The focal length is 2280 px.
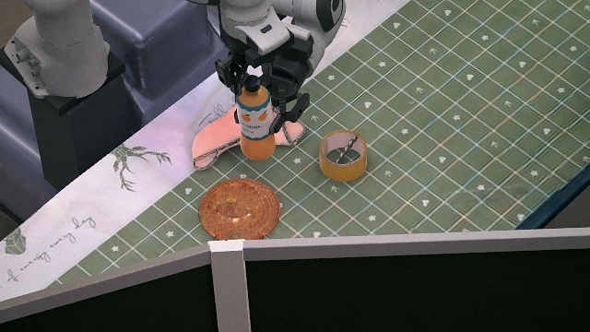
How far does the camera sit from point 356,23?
460.6 cm

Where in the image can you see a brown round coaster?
[244,202]

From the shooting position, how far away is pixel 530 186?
170.78 inches

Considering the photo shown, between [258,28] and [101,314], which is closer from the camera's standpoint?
[101,314]

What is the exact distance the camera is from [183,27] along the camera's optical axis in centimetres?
464.9

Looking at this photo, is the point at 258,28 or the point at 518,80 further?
the point at 518,80

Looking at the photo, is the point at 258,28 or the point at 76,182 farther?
the point at 76,182

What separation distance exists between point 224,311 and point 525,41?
1607 millimetres

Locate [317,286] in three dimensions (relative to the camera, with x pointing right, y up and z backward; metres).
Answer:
(0.031, -0.163, -3.093)

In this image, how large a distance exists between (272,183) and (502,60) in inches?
21.37

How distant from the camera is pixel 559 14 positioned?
4.60m

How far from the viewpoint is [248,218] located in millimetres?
4308

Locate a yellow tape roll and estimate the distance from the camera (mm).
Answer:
(343, 170), 4331 mm

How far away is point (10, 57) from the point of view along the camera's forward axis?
179.04 inches

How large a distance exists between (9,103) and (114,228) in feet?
2.49

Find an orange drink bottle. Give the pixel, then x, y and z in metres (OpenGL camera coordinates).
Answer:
(257, 120), at (-0.068, 0.084, -4.190)

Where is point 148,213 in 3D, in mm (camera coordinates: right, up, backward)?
(-277, -90, -4329)

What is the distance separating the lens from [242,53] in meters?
4.04

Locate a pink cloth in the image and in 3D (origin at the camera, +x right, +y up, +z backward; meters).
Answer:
(222,126), at (-0.140, 0.076, -4.433)

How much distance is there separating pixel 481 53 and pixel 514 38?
79 millimetres

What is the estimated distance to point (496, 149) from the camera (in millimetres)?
4395
